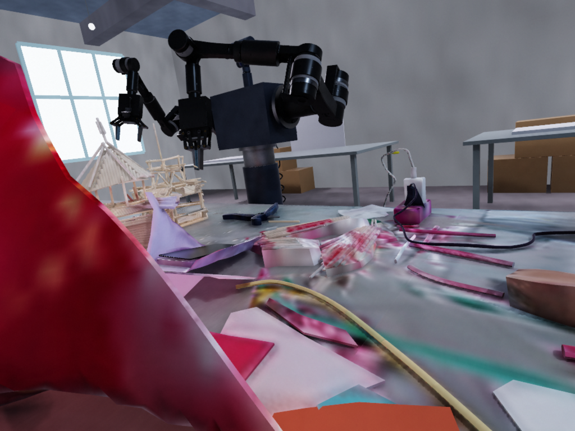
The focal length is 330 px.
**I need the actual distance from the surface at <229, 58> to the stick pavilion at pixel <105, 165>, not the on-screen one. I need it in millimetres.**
about 536 millimetres

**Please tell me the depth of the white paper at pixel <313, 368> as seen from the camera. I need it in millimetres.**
about 288 millimetres

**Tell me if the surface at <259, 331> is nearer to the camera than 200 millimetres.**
no

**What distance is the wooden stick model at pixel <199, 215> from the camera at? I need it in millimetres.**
about 1026 millimetres

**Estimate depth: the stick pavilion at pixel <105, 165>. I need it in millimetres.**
about 637 millimetres

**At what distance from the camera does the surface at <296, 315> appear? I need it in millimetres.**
about 377 millimetres

